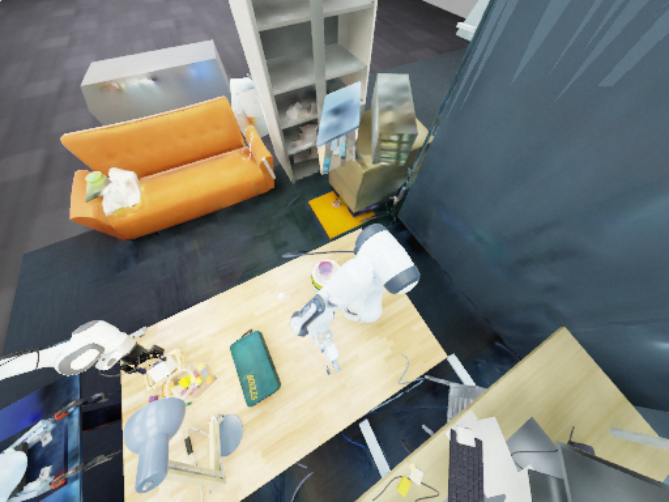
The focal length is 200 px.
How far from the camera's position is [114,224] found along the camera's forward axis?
5.987 ft

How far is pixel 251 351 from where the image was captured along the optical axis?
100.1 centimetres

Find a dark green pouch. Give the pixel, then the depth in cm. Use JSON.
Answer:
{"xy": [256, 368], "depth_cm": 96.7}

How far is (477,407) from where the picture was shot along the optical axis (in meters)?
0.837

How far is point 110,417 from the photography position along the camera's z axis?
3.434ft

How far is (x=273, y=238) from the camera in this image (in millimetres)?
2220

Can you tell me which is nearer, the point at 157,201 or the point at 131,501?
the point at 131,501

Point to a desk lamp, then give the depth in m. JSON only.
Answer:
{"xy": [148, 426], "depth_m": 0.553}

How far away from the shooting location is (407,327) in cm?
111.2

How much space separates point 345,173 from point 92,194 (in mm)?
2295

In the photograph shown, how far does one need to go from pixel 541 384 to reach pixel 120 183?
10.835ft

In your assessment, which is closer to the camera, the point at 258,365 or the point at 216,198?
the point at 258,365

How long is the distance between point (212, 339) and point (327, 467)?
123.0cm

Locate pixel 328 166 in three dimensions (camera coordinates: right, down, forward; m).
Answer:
(-0.044, -0.630, 1.473)

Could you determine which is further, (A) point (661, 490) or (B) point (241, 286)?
(B) point (241, 286)

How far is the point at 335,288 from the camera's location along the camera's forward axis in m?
0.583

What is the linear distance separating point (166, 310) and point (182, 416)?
1.671 meters

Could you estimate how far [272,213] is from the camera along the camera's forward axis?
237.8 centimetres

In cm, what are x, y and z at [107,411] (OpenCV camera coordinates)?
(-120.6, 85.1, 104.9)
